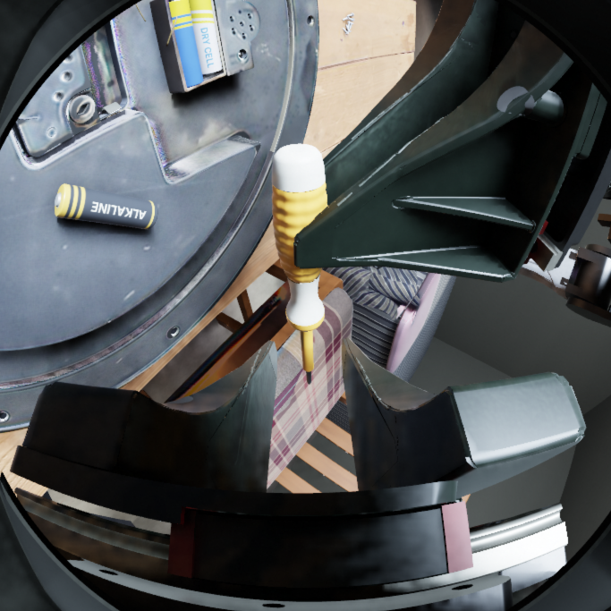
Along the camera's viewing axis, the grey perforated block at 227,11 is 11.8 cm out.
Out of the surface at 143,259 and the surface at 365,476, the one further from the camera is the surface at 143,259.
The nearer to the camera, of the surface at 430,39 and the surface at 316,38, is the surface at 430,39.
